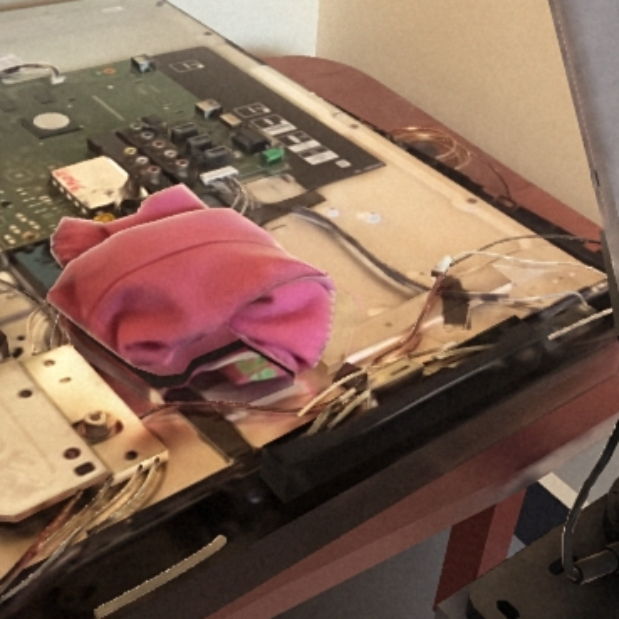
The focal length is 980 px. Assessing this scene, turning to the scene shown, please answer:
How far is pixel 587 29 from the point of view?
0.26 meters

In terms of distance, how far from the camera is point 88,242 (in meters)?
0.53

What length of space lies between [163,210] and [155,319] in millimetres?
107

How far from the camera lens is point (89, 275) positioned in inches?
18.98

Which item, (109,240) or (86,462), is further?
(109,240)

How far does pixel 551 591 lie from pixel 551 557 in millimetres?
17

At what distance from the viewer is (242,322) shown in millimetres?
482

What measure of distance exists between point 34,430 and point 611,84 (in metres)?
0.31

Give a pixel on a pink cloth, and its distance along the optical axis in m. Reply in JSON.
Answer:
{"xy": [180, 249], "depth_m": 0.501}

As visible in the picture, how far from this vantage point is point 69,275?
48.9cm

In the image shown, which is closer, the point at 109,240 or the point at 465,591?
the point at 465,591

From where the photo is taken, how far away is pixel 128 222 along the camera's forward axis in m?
0.55

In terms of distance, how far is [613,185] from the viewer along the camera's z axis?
0.29 metres

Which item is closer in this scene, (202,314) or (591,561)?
(591,561)

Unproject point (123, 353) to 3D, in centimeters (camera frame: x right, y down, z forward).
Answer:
(-8.5, 2.0, 45.9)

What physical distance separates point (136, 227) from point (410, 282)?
0.16m

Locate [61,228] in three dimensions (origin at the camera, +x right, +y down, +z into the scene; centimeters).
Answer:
(-13.1, -4.3, 53.4)

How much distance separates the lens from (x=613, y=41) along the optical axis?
264mm
